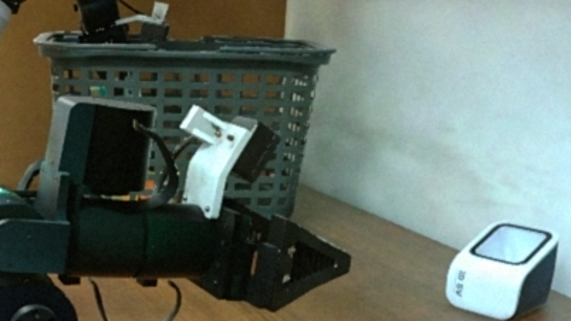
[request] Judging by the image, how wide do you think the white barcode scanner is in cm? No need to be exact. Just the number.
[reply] 12
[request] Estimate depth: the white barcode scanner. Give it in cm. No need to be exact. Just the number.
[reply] 112
